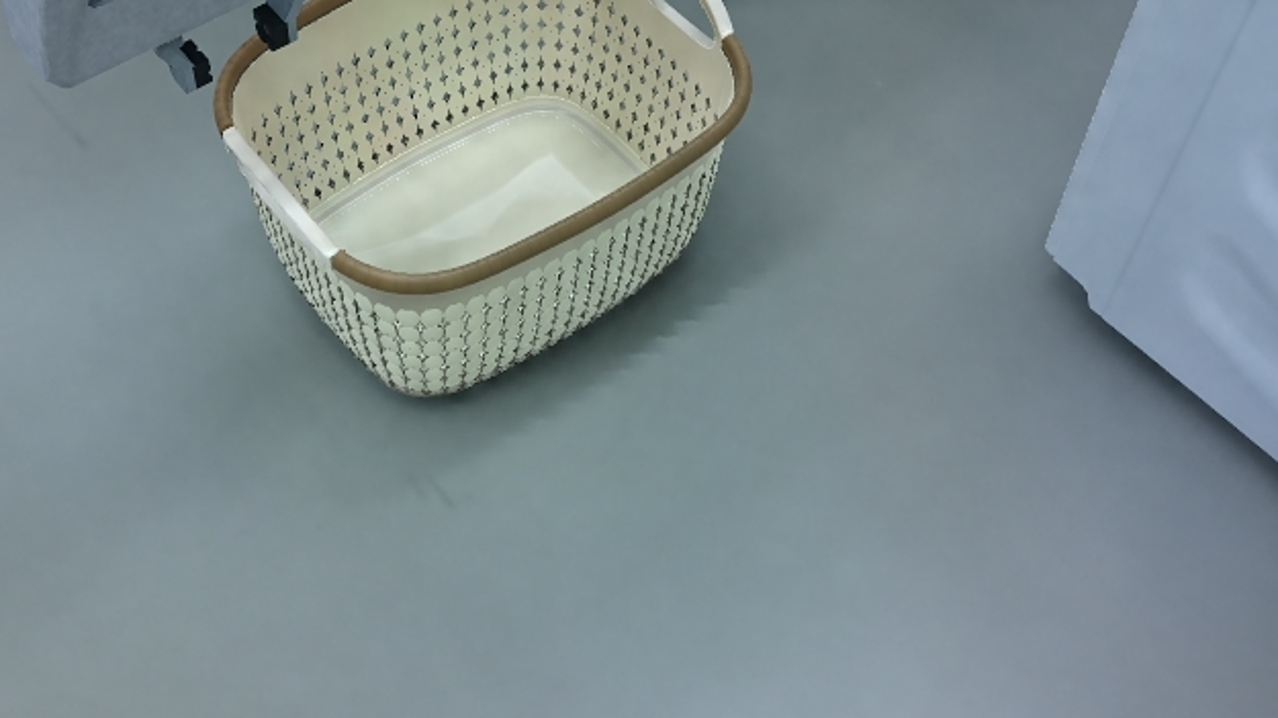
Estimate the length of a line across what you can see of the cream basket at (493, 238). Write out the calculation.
Physical span: about 27.8 cm
Edge pixels: (253, 198), (709, 198)
Span in pixels = 709 - 253 = 456 px
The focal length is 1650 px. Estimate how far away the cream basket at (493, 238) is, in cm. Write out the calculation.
Depth = focal length * physical span / span in pixels = 1650 * 27.8 / 456 = 100.6 cm
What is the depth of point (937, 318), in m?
1.07
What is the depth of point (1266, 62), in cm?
83.4
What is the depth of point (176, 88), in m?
1.17
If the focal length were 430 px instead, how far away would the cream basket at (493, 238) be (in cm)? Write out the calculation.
Depth = focal length * physical span / span in pixels = 430 * 27.8 / 456 = 26.2 cm
